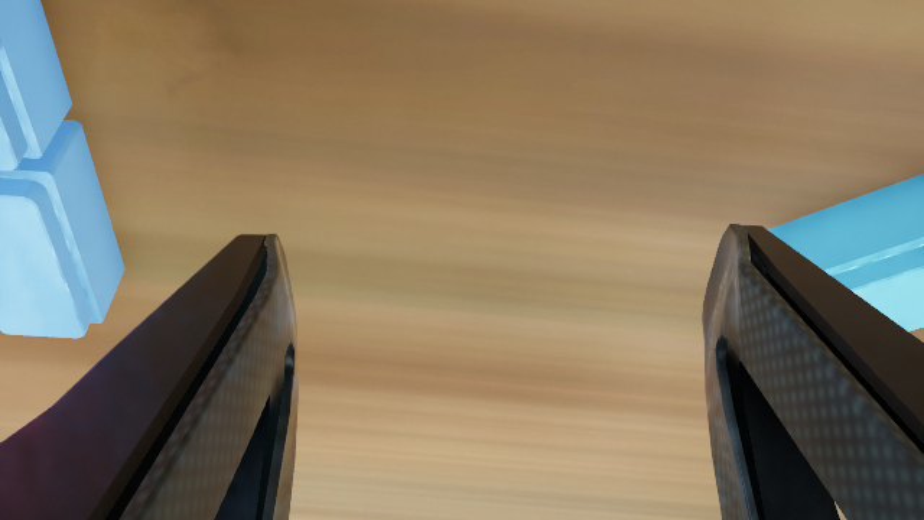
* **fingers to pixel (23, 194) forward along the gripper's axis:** 4.7 centimetres
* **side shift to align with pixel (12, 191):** 8.1 centimetres left
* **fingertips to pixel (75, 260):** 10.3 centimetres
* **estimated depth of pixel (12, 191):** 14.4 centimetres
